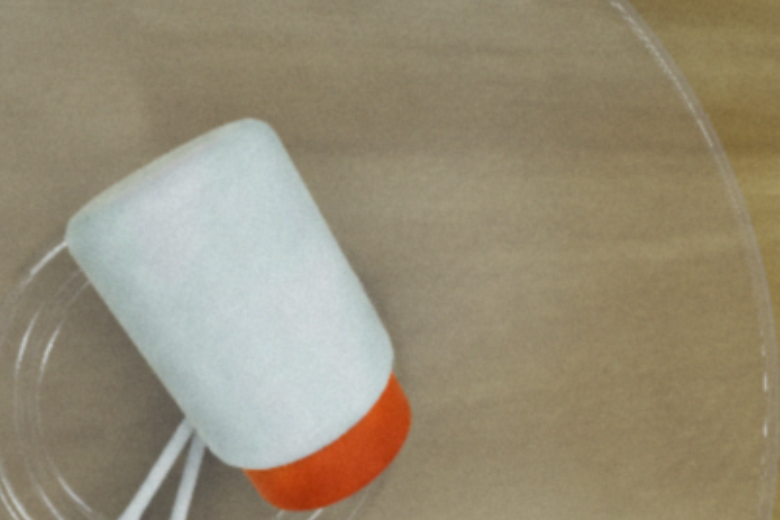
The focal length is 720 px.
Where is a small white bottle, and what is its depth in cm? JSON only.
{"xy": [241, 338], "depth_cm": 9.6}
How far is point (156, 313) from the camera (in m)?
0.095
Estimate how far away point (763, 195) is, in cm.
19.2
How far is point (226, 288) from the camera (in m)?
0.094
